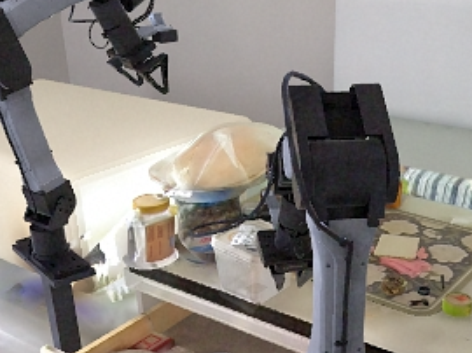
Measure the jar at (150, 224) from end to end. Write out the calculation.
Real span ≈ 14.3 cm
Edge pixels: (150, 193), (150, 269)
Apparent span = 269 − 193 = 76 px
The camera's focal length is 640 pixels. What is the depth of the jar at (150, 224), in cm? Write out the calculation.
Depth = focal length × real span / apparent span = 640 × 14.3 / 76 = 120.4 cm
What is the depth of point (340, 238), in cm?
58.0
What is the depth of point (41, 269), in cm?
121.3
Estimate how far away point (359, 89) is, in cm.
61.4
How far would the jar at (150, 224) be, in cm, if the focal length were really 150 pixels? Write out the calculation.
Depth = focal length × real span / apparent span = 150 × 14.3 / 76 = 28.2 cm
